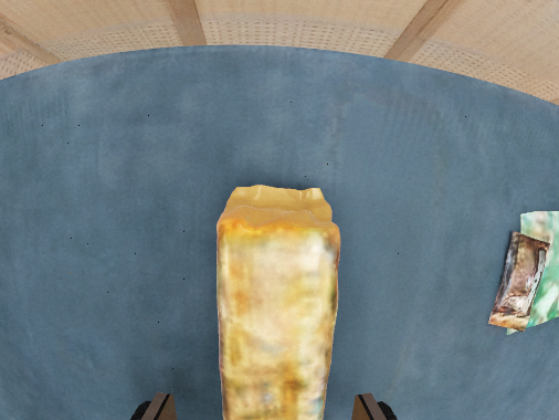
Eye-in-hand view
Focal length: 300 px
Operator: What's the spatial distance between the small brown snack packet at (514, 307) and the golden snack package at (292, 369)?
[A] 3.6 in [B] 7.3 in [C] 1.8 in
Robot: B
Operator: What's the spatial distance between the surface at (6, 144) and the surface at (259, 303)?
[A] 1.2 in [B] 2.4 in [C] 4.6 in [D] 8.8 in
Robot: D
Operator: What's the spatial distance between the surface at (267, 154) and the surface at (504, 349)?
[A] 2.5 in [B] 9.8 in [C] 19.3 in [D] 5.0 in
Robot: B
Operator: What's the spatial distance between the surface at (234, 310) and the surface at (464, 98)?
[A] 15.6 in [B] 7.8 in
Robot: B
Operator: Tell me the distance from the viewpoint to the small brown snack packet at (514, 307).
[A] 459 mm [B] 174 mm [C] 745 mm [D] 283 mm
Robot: B
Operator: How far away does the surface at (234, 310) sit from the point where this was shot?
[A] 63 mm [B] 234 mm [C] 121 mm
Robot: C
